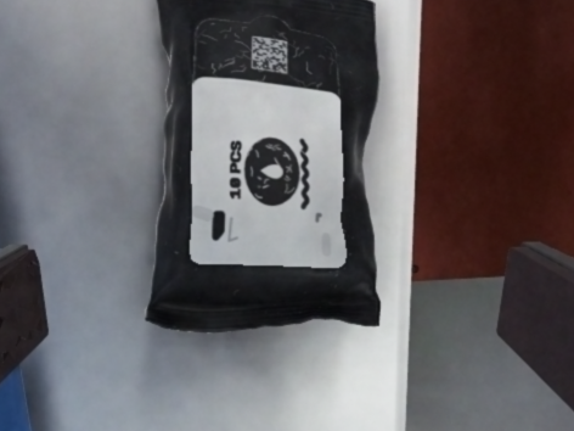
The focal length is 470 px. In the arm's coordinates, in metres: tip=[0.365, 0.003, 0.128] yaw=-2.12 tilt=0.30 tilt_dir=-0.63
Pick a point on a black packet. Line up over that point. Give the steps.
Black packet: at (259, 263)
Spot straight below the gripper: (268, 276)
Gap right in the picture ≈ -0.004 m
Gap up in the picture ≈ 0.005 m
Picture right, in the arm's axes = (cos(yaw), sin(yaw)) = (cos(-2.12), sin(-2.12)) = (-0.522, -0.853)
Picture up, in the arm's axes = (-sin(yaw), cos(yaw)) = (0.853, -0.522)
Move = gap right × picture right + gap up × picture up = -0.004 × (-0.522, -0.853) + 0.005 × (0.853, -0.522) = (0.006, 0.001) m
Goal = tip + move = (0.365, 0.003) + (0.006, 0.001) = (0.371, 0.004) m
Distance to move = √(0.006² + 0.001²) = 0.006 m
Lined up already (within 0.02 m)? 0.006 < 0.02, so yes
